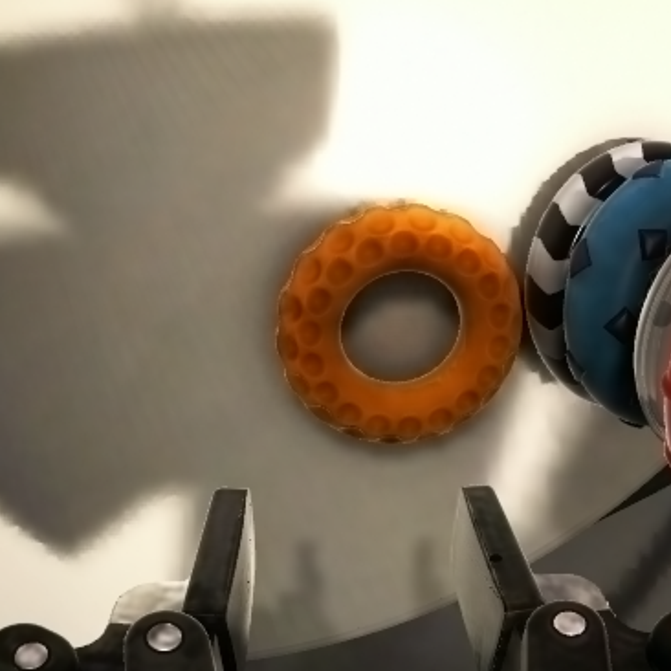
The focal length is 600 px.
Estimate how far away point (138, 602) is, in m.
0.084
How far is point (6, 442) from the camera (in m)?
0.231
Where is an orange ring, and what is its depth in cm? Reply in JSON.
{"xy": [323, 382], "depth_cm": 20.1}
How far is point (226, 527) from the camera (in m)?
0.100
